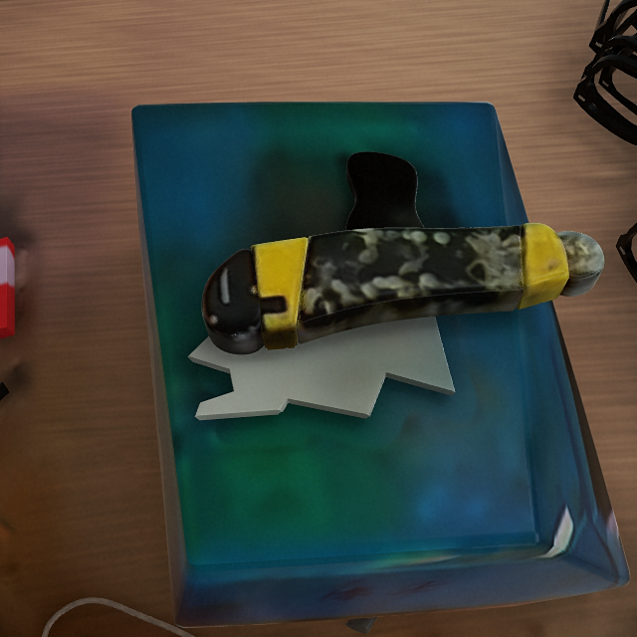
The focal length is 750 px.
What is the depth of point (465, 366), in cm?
29.5
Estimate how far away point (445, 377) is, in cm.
28.4
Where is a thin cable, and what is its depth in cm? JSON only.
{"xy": [51, 621], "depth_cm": 37.0}
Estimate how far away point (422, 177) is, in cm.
35.6
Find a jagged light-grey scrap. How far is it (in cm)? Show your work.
Position in the image: (353, 381)
Edges: (231, 382), (446, 363)
Size in the image = √((446 - 231)² + (382 - 363)²) = 216 px
Physical size ≈ 8.2 cm
Distance from the camera = focal length · physical size / size in the image = 750 · 8.2 / 216 = 28.5 cm
